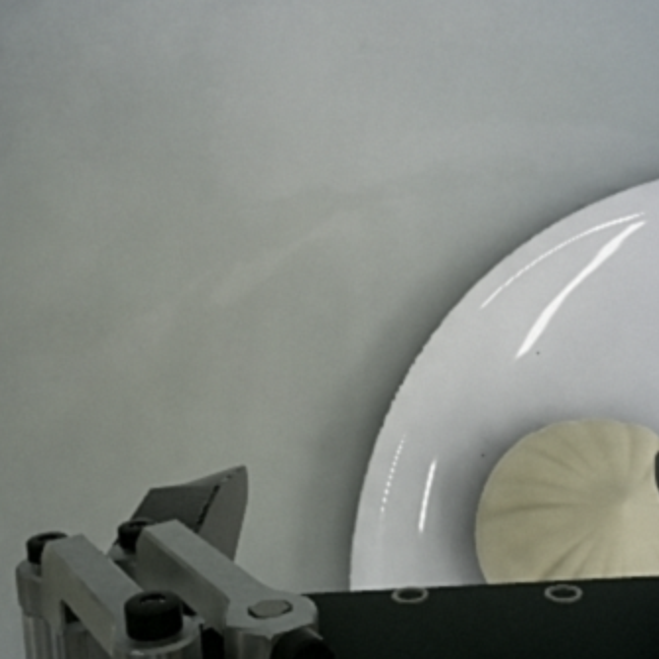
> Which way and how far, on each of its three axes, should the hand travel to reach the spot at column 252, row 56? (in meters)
0.072 meters to the left, 0.104 meters up, 0.240 meters forward.
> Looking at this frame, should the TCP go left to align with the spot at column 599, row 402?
No.
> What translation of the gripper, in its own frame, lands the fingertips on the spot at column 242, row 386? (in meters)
0.067 meters to the left, 0.021 meters down, 0.158 meters forward.
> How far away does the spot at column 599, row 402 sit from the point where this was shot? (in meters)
~0.379 meters.
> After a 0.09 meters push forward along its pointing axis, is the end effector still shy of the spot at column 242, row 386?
Yes.
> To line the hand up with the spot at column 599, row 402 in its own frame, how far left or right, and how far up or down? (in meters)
0.061 meters to the right, 0.023 meters down.
